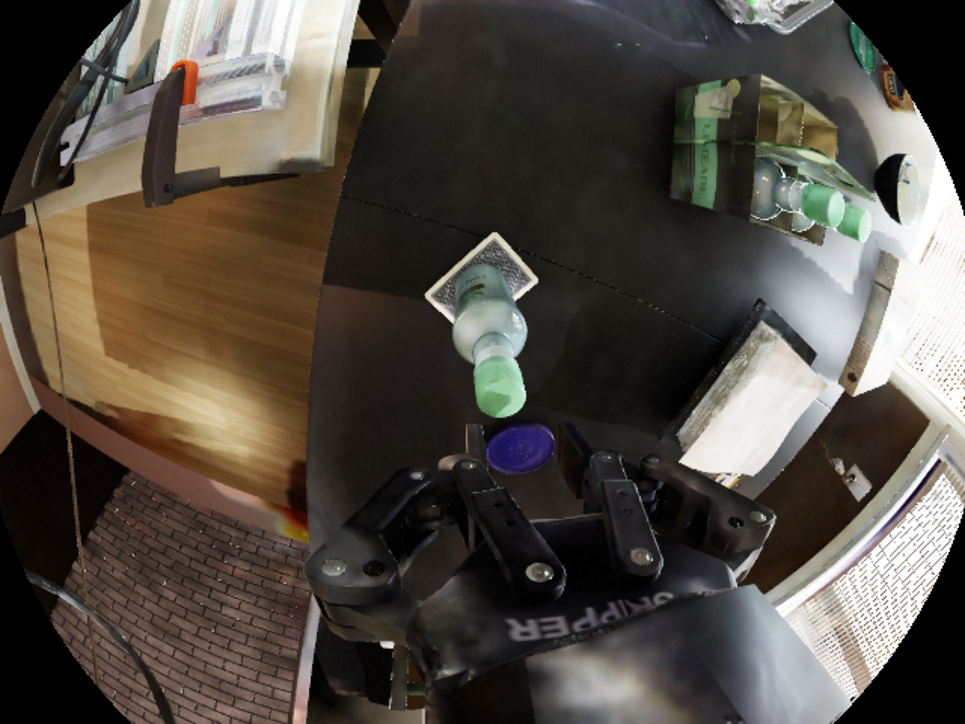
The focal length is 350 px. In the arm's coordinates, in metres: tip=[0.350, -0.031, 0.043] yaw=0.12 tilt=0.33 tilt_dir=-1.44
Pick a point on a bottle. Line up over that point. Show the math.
Bottle: pixel (483, 296)
Spot straight below the gripper: (502, 361)
Error right in the image ≈ -0.013 m
Error up in the image ≈ 0.038 m
Image right, in the arm's axes = (cos(yaw), sin(yaw)) = (cos(0.12), sin(0.12)) = (0.993, 0.120)
Image up, in the arm's axes = (-sin(yaw), cos(yaw)) = (-0.120, 0.993)
Move = error right · image right + error up · image up = -0.013 · (0.993, 0.120) + 0.038 · (-0.120, 0.993) = (-0.017, 0.036) m
Target = tip + move = (0.350, -0.031) + (-0.017, 0.036) = (0.333, 0.005) m
Distance to move = √((-0.017)² + 0.036²) = 0.040 m
Lined up already (within 0.02 m)? 0.040 ≥ 0.02, so no
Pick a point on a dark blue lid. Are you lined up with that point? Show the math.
Dark blue lid: pixel (536, 445)
Spot straight below the gripper: (502, 361)
Error right in the image ≈ 0.067 m
Error up in the image ≈ -0.188 m
Image right, in the arm's axes = (cos(yaw), sin(yaw)) = (cos(0.12), sin(0.12)) = (0.993, 0.120)
Image up, in the arm's axes = (-sin(yaw), cos(yaw)) = (-0.120, 0.993)
Move = error right · image right + error up · image up = 0.067 · (0.993, 0.120) + (-0.188) · (-0.120, 0.993) = (0.089, -0.179) m
Target = tip + move = (0.350, -0.031) + (0.089, -0.179) = (0.439, -0.210) m
Distance to move = √(0.089² + (-0.179)²) = 0.200 m
Lined up (within 0.02 m)? 0.200 ≥ 0.02, so no
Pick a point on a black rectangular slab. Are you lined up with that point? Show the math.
Black rectangular slab: pixel (781, 325)
Spot straight below the gripper: (502, 361)
Error right in the image ≈ 0.359 m
Error up in the image ≈ 0.006 m
Image right, in the arm's axes = (cos(yaw), sin(yaw)) = (cos(0.12), sin(0.12)) = (0.993, 0.120)
Image up, in the arm's axes = (-sin(yaw), cos(yaw)) = (-0.120, 0.993)
Move = error right · image right + error up · image up = 0.359 · (0.993, 0.120) + 0.006 · (-0.120, 0.993) = (0.356, 0.049) m
Target = tip + move = (0.350, -0.031) + (0.356, 0.049) = (0.706, 0.018) m
Distance to move = √(0.356² + 0.049²) = 0.359 m
Lined up (within 0.02 m)? 0.359 ≥ 0.02, so no
